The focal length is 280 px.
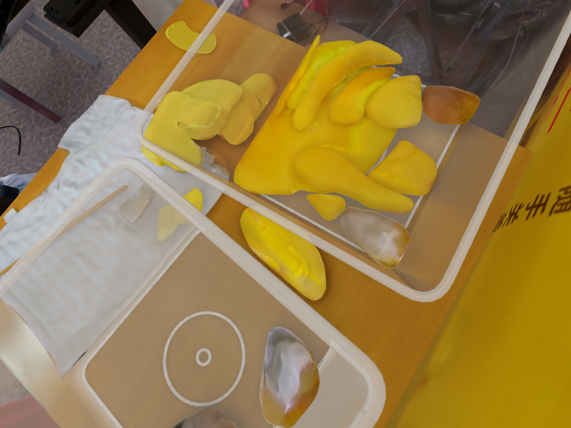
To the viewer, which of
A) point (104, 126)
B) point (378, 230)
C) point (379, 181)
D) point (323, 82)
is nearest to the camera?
point (378, 230)

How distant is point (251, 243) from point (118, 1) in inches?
21.45

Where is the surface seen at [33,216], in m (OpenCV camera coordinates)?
(-0.359, -0.001, 0.456)

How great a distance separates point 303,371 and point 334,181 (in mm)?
206

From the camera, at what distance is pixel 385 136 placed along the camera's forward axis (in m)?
0.340

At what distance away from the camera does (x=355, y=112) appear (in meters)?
0.344

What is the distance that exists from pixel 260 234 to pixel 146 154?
0.718ft

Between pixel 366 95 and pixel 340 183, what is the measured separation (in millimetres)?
130

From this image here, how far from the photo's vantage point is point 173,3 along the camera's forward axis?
2.899 ft

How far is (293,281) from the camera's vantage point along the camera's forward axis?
0.328 meters

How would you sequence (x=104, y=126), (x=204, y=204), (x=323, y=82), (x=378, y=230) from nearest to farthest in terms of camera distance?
(x=378, y=230)
(x=323, y=82)
(x=204, y=204)
(x=104, y=126)

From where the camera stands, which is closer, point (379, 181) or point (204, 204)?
point (379, 181)

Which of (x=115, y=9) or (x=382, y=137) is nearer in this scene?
(x=382, y=137)

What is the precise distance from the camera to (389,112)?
33.4 centimetres

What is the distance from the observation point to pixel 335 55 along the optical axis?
0.362 m

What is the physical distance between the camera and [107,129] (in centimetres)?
46.3

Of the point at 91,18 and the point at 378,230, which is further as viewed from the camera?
the point at 91,18

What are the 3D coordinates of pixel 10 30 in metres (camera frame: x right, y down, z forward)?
(-0.843, -0.586, 0.964)

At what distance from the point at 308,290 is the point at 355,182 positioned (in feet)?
0.452

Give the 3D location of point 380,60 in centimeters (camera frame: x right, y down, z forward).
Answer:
(13.4, -20.7, 34.7)

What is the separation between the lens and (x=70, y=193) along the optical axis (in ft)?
1.479

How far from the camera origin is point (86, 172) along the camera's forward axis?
451 mm

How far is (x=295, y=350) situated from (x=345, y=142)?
25.3cm
